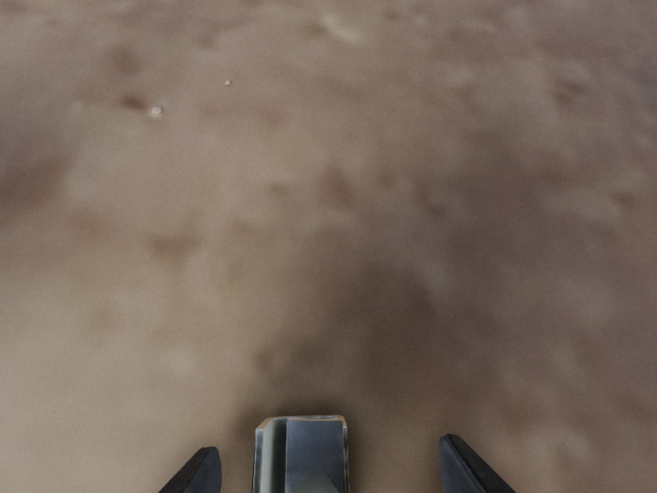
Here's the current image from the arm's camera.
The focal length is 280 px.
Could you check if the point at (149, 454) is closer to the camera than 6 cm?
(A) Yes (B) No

(B) No

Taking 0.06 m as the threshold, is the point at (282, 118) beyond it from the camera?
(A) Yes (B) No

(A) Yes

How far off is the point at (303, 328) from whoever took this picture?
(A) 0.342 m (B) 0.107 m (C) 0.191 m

(B) 0.107 m

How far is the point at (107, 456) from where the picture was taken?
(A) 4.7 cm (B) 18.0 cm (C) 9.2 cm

(C) 9.2 cm

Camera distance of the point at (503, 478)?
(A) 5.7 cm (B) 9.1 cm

(B) 9.1 cm

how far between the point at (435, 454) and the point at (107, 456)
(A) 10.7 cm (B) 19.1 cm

(A) 10.7 cm

